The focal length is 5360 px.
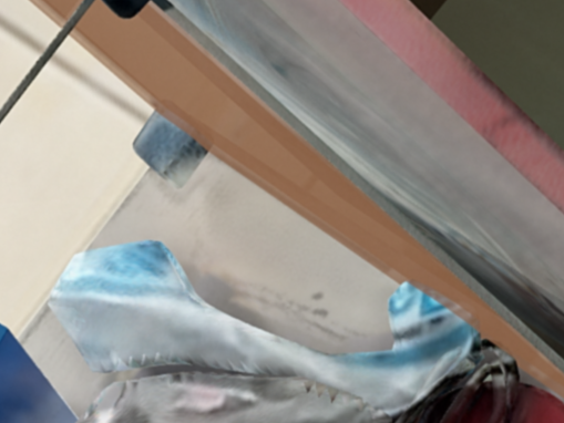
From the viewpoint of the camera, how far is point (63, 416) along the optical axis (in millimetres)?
2109

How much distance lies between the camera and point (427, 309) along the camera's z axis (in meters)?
2.049

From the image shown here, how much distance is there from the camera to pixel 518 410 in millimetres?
2024

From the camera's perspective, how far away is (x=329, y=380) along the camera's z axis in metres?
2.061

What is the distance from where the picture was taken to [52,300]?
2.135 m

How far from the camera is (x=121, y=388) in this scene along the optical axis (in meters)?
2.105

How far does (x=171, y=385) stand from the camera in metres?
2.095

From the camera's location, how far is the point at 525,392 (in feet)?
6.645

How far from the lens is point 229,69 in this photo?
69.06 inches
